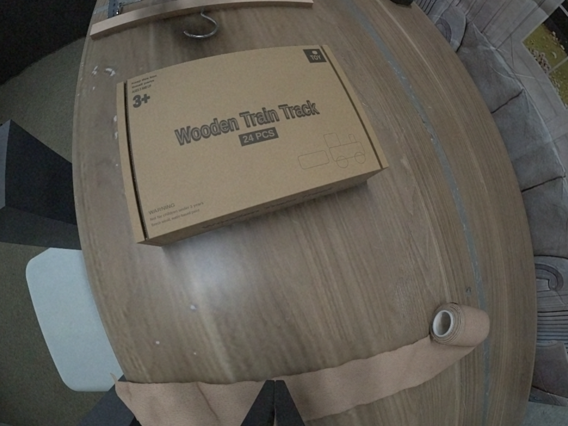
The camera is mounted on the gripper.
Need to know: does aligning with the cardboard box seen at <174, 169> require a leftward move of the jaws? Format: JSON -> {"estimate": true}
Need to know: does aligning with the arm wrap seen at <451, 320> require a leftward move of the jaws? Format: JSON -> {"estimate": false}
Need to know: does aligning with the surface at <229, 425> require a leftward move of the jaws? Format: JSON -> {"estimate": true}
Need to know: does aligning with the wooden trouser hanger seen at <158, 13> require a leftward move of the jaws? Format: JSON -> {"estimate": true}
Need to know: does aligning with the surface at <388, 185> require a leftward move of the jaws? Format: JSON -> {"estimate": false}
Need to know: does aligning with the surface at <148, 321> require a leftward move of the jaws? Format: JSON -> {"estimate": true}
